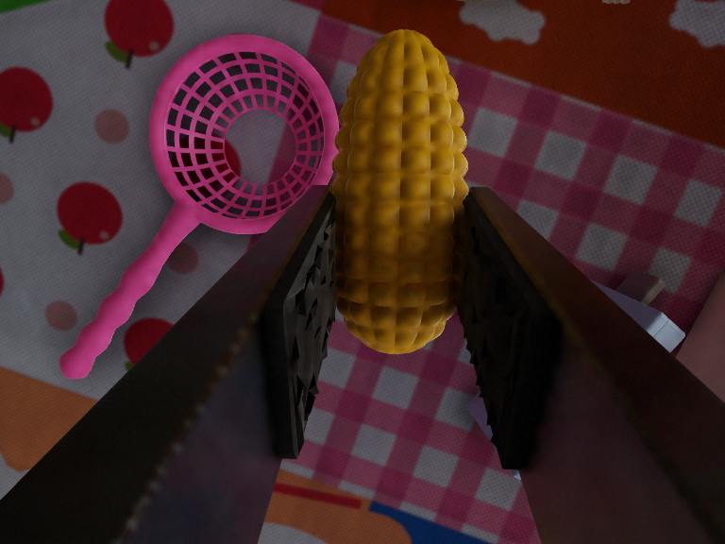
Prompt: Does the spot at (111, 192) appear deeper in the image than the pink toy scoop net @ (189, 216)?
A. No
B. Yes
Response: B. Yes

Prompt: Check whether the distance from the camera to the spot at (446, 176) exceeds 0.1 m.
A. Yes
B. No
Response: B. No

Prompt: Which of the two, the yellow toy corn cob @ (400, 221) or the spot at (588, 270), is further from the camera?
A. the spot at (588, 270)
B. the yellow toy corn cob @ (400, 221)
Response: A. the spot at (588, 270)

Prompt: I'd like to know which is nearer the camera: the spot at (65, 192) or the spot at (270, 53).
A. the spot at (270, 53)
B. the spot at (65, 192)
Response: A. the spot at (270, 53)

Prompt: Estimate the camera's range to the spot at (371, 503).
A. 0.198 m
B. 0.113 m
Response: A. 0.198 m

Prompt: The spot at (414, 372) is how far from the camera?
A. 0.190 m
B. 0.401 m
Response: A. 0.190 m

